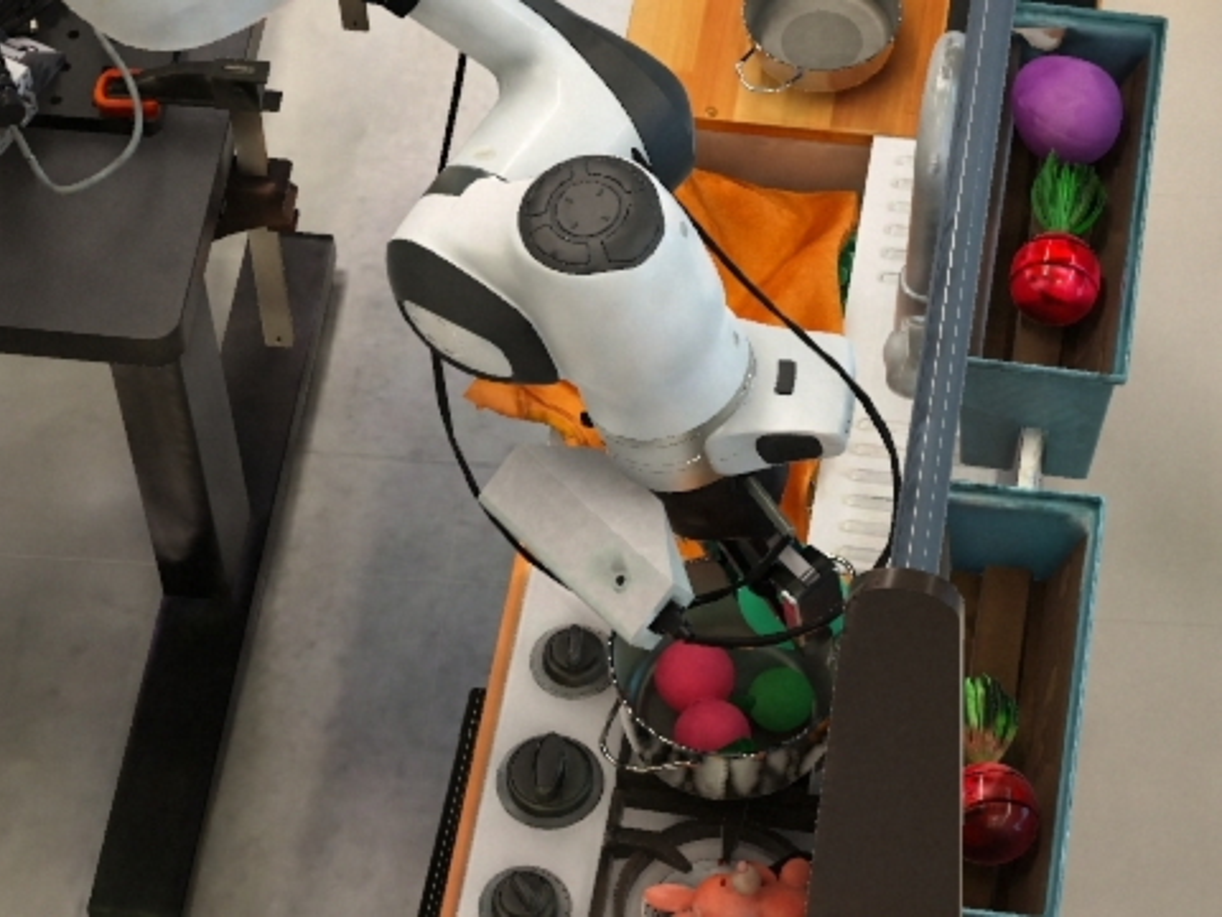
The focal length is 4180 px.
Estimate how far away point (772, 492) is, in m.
2.129
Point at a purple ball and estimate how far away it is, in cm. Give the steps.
Location: (1070, 90)
Edges: (1013, 110), (1122, 110)
Apparent span = 1122 - 1013 = 109 px
Actual span ~ 6.2 cm
Distance from the camera = focal length * actual span / apparent span = 4180 * 6.2 / 109 = 237.8 cm
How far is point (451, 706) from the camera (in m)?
3.044
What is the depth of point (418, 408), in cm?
320.1
